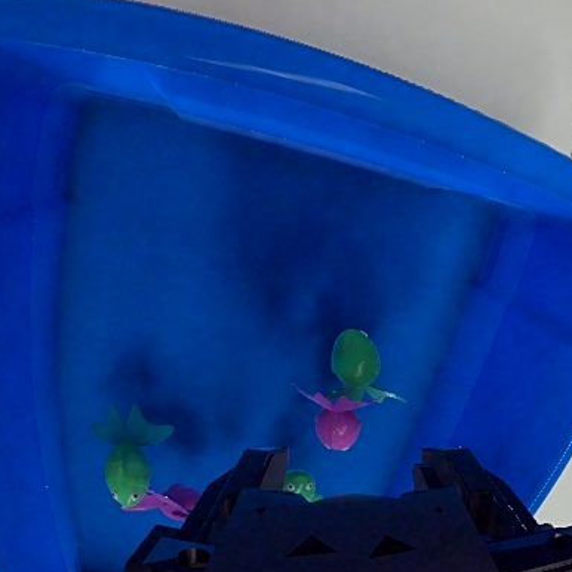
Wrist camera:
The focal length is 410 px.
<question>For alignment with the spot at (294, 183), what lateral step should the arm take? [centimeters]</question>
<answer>left by 2 centimeters</answer>
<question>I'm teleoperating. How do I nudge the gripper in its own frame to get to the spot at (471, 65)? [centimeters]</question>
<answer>right by 5 centimeters; up by 15 centimeters; forward by 2 centimeters</answer>
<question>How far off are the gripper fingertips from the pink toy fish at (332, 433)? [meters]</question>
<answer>0.01 meters</answer>
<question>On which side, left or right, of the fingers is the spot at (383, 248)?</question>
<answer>right</answer>
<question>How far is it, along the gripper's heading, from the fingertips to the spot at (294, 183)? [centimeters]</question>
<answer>1 centimeter</answer>
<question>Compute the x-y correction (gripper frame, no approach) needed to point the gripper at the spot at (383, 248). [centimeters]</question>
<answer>right by 1 centimeter; up by 7 centimeters</answer>
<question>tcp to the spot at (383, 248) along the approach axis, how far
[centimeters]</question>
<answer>3 centimeters</answer>
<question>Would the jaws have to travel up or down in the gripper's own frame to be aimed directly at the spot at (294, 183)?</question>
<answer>up</answer>
